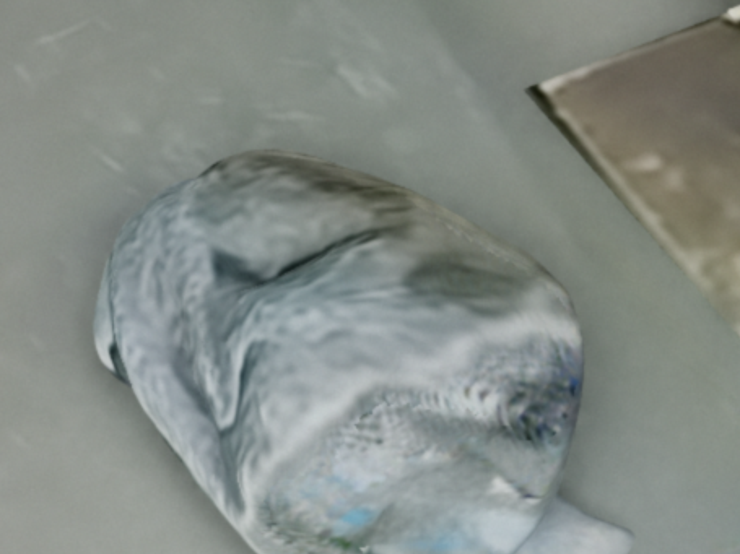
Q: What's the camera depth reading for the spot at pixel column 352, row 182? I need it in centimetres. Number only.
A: 95.2
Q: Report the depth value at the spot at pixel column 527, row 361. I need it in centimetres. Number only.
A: 91.1
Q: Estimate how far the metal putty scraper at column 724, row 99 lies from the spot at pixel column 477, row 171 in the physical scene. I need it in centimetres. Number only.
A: 9.7
